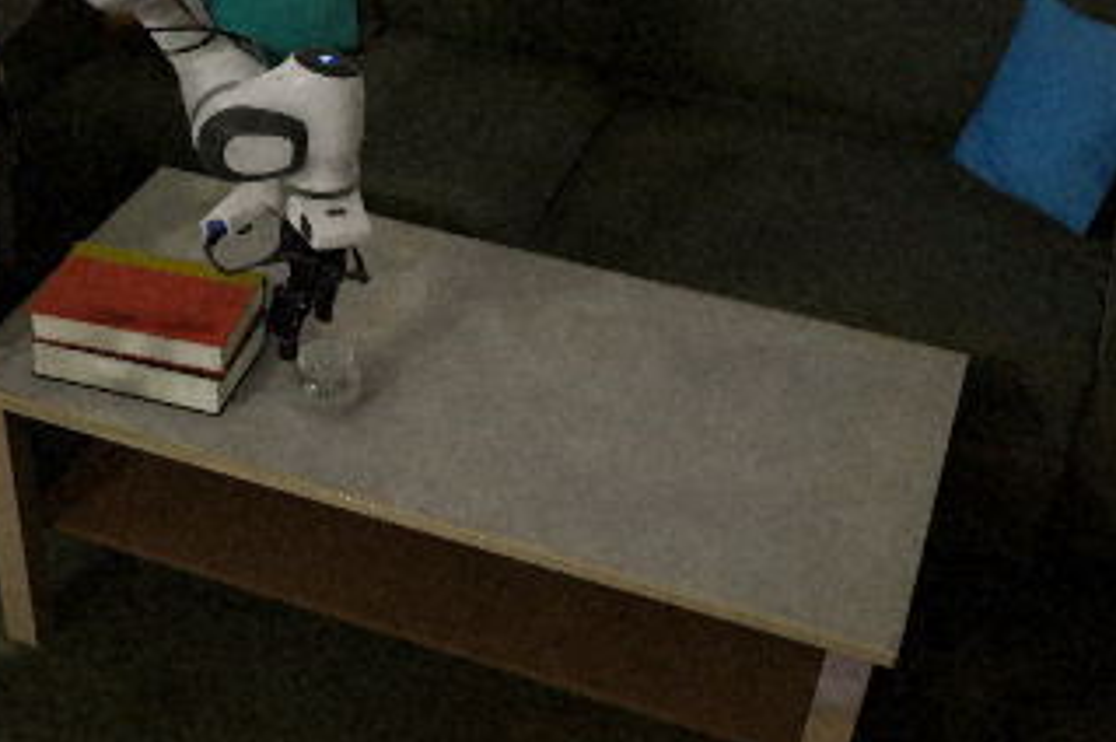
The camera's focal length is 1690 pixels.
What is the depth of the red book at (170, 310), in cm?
200.4
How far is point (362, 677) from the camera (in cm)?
224.4
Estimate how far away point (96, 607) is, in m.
2.34
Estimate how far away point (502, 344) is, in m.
2.07
